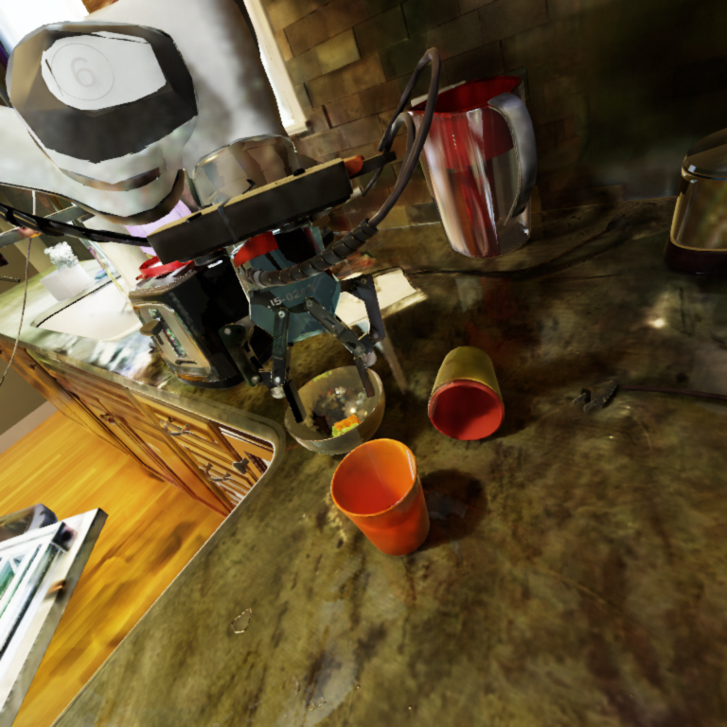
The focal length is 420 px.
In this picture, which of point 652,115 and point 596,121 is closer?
point 652,115

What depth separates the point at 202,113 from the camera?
300 millimetres

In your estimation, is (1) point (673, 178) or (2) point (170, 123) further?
(1) point (673, 178)

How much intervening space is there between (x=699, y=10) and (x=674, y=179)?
0.21 m

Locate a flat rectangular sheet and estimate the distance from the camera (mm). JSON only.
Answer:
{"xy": [398, 290], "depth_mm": 760}

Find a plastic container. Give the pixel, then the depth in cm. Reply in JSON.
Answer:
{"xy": [394, 527], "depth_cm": 33.7}

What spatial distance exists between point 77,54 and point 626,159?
0.75 meters

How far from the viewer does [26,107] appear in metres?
0.26

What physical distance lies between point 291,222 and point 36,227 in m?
0.22

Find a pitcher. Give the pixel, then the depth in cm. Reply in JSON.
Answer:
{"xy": [482, 114], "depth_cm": 58.7}

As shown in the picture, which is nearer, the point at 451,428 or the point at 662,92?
the point at 451,428

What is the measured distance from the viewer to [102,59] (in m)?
0.26

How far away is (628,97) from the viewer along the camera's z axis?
2.076ft

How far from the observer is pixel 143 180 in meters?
0.32

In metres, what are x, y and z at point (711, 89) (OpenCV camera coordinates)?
(0.478, -0.377, 0.580)

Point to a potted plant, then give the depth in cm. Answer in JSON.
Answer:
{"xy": [71, 279], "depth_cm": 165.6}

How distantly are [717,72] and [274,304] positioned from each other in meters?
0.68

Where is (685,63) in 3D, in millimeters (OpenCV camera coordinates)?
(441, -410, 577)

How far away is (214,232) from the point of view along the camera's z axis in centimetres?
26.6

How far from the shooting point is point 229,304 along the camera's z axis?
26.36 inches

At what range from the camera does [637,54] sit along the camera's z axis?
0.60 m
